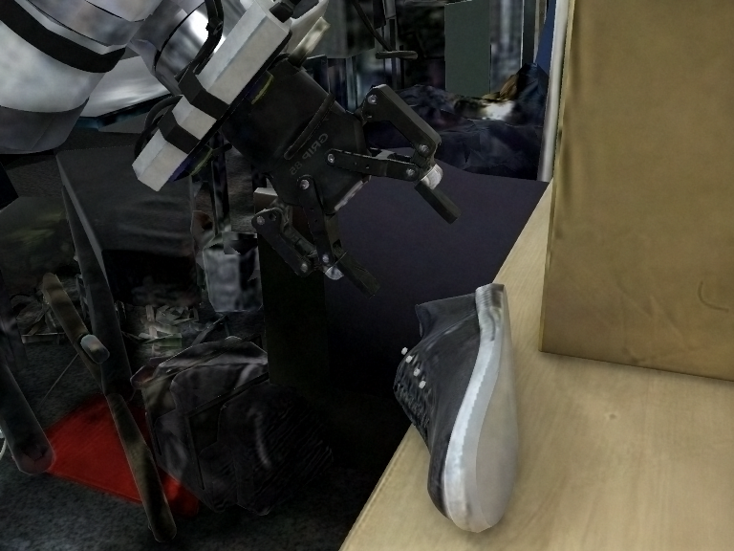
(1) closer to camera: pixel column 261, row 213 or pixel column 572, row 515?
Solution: Pixel column 572, row 515
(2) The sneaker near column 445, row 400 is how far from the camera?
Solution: 40.2 cm
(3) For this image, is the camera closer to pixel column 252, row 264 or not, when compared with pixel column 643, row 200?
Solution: No
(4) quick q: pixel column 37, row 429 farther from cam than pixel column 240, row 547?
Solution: Yes
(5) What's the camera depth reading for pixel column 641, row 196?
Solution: 47.9 cm
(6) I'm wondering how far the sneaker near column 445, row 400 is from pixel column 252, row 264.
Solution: 190.5 cm
